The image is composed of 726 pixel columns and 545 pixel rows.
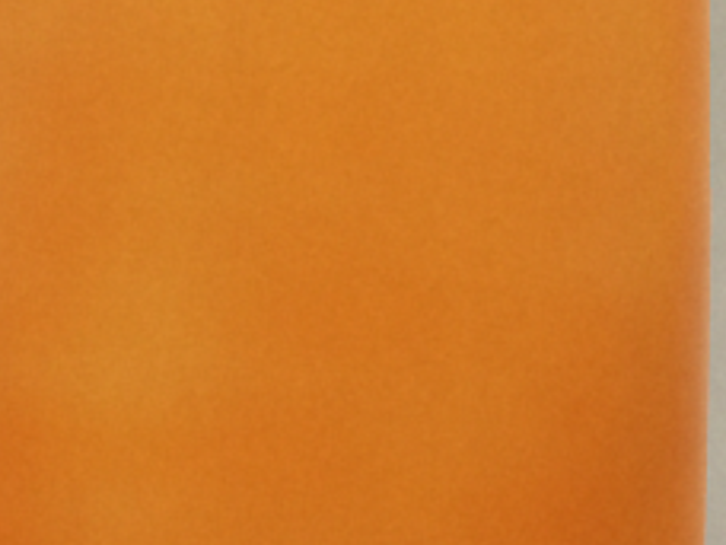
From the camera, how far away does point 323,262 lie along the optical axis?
5.6 centimetres

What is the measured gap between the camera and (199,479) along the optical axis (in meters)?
0.056

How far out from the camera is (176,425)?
0.186ft

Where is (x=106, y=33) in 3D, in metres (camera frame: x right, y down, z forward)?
(-0.011, -0.010, 0.059)

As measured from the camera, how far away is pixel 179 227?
0.187 ft

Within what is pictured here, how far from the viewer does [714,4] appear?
0.108 m

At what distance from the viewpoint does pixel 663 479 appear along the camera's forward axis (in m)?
0.063

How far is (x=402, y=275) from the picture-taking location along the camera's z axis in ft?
0.186

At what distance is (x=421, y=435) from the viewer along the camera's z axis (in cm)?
5.7

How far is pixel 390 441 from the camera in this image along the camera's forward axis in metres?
0.056
